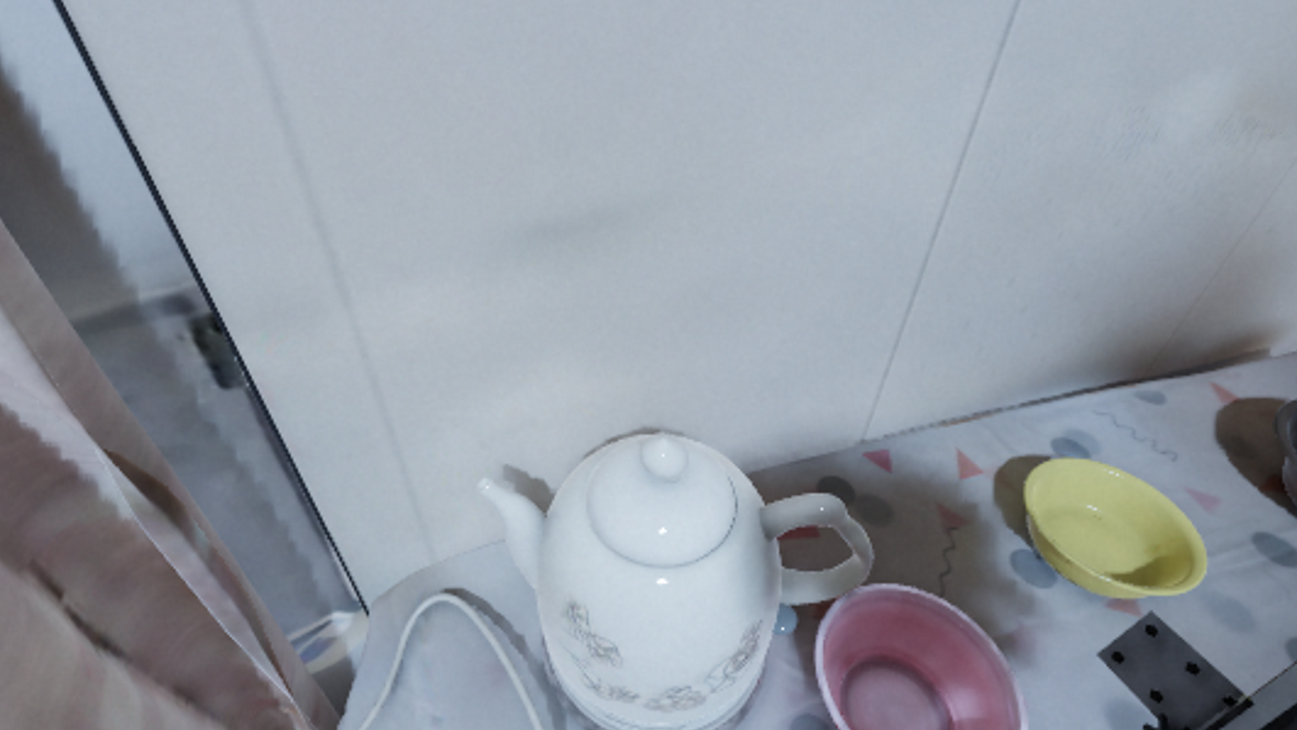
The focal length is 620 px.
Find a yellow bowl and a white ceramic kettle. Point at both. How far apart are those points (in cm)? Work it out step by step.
Yellow bowl: pixel (1146, 545), depth ≈ 49.2 cm
White ceramic kettle: pixel (697, 670), depth ≈ 32.9 cm
Gap across the image ≈ 37.2 cm
Depth gap = 49.2 − 32.9 = 16.3 cm
Straight-line distance = √(gap across the image² + depth gap²) = √(37.2² + 16.3²) = 40.6 cm
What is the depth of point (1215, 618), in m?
0.454
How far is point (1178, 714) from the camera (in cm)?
22.1
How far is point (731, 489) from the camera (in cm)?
35.3
